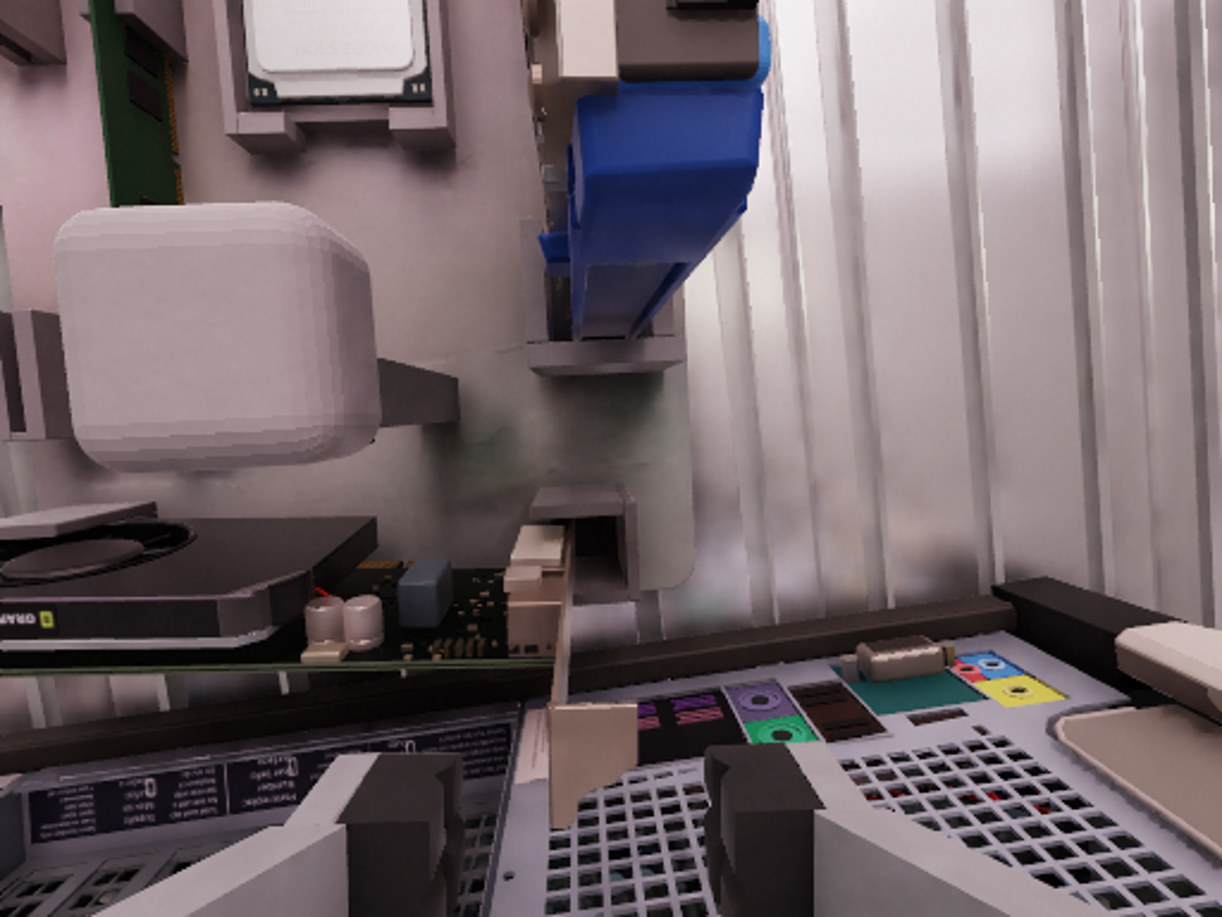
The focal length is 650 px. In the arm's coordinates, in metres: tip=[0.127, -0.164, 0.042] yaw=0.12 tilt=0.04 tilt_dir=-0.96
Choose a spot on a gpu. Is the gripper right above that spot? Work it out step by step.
Gpu: at (328, 622)
Spot straight below the gripper: (584, 768)
Offset right in the image ~ -0.056 m
Offset up in the image ~ 0.005 m
Image right, in the arm's axes = (cos(yaw), sin(yaw)) = (cos(0.12), sin(0.12)) = (0.993, 0.120)
Image up, in the arm's axes = (-sin(yaw), cos(yaw)) = (-0.120, 0.993)
Move = offset right * image right + offset up * image up = -0.056 * (0.993, 0.120) + 0.005 * (-0.120, 0.993) = (-0.056, -0.002) m
Goal = tip + move = (0.127, -0.164) + (-0.056, -0.002) = (0.071, -0.166) m
Length of the move = sqrt((-0.056)**2 + (-0.002)**2) = 0.056 m
Lined up (within 0.02 m)? 0.056 >= 0.02, so no
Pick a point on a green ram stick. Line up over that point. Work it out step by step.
Green ram stick: at (137, 79)
Spot straight below the gripper: (584, 768)
Offset right in the image ~ -0.119 m
Offset up in the image ~ 0.140 m
Image right, in the arm's axes = (cos(yaw), sin(yaw)) = (cos(0.12), sin(0.12)) = (0.993, 0.120)
Image up, in the arm's axes = (-sin(yaw), cos(yaw)) = (-0.120, 0.993)
Move = offset right * image right + offset up * image up = -0.119 * (0.993, 0.120) + 0.140 * (-0.120, 0.993) = (-0.135, 0.125) m
Goal = tip + move = (0.127, -0.164) + (-0.135, 0.125) = (-0.008, -0.039) m
Length of the move = sqrt((-0.135)**2 + 0.125**2) = 0.184 m
Lined up already (within 0.02 m)? 0.184 >= 0.02, so no
